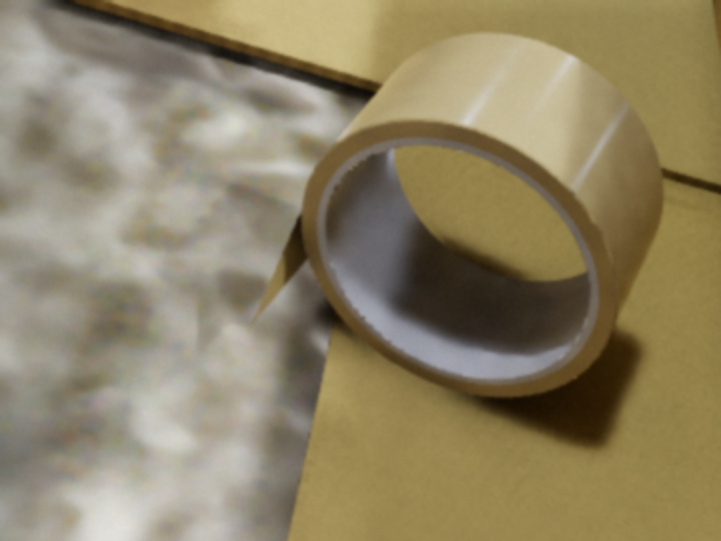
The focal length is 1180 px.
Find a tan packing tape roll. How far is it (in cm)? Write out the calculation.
Location: (425, 329)
Endpoints: (416, 375), (546, 44)
Size in pixels = sqrt((546 - 416)**2 + (375 - 44)**2) = 356 px
Real size ~ 10.1 cm
Depth = focal length * real size / size in pixels = 1180 * 10.1 / 356 = 33.5 cm
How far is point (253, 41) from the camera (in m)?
0.416
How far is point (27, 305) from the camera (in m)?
0.329
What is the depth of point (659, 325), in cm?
39.5
